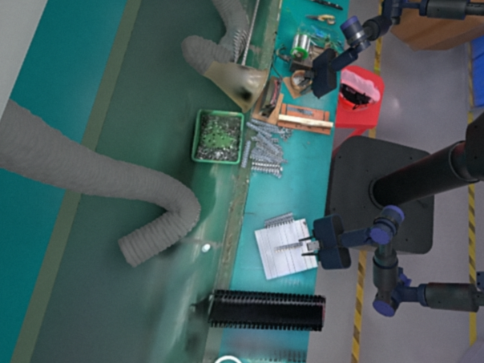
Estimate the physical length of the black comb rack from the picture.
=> about 39.6 cm
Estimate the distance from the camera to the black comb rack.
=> about 111.3 cm
